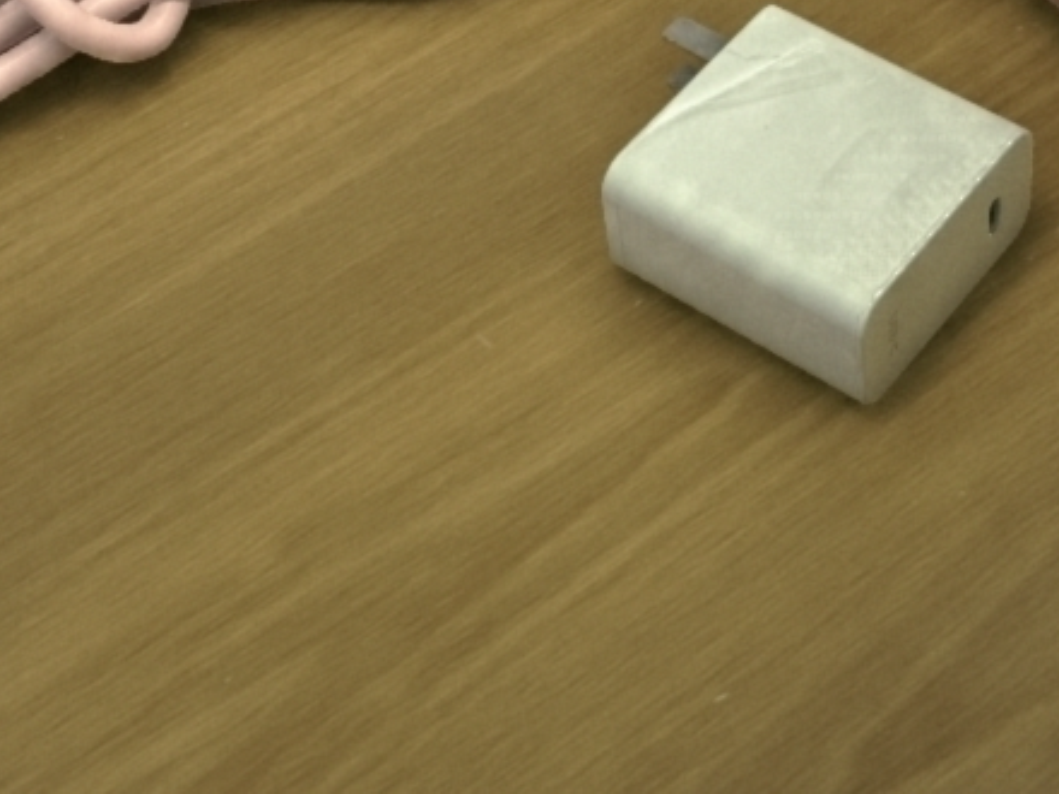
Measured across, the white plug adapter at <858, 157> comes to 6 cm.
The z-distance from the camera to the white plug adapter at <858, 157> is 45 cm.
